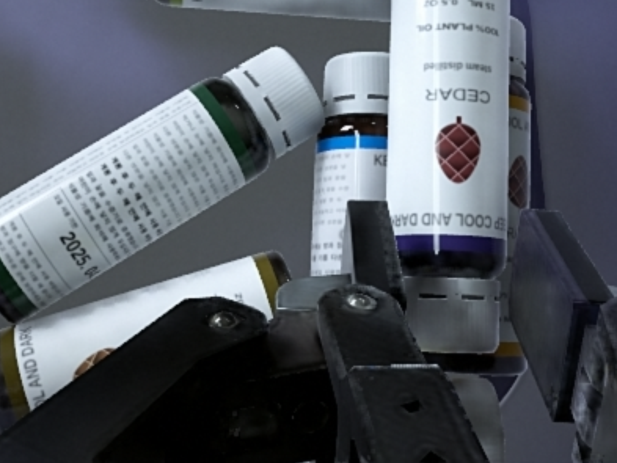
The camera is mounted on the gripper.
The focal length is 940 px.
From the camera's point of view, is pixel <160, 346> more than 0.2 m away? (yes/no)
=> no
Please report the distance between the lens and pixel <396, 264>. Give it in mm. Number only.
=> 147
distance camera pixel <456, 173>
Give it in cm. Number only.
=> 17.5
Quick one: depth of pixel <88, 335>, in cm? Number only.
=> 18.5
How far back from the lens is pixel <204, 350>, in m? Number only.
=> 0.117
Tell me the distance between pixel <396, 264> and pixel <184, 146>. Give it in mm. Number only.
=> 61
